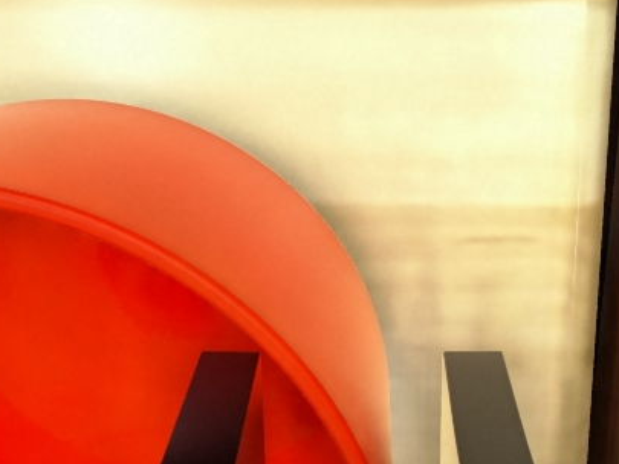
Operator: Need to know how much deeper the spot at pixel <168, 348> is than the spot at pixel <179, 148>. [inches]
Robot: ~1.0 in.
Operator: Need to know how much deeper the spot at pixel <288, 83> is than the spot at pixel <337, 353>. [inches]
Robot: ~1.2 in.
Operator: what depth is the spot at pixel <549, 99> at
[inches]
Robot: ~5.1 in.
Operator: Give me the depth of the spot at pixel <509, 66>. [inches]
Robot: ~5.1 in.
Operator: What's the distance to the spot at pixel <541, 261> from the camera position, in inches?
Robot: ~5.4 in.
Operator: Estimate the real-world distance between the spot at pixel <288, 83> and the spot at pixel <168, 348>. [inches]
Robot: ~1.6 in.
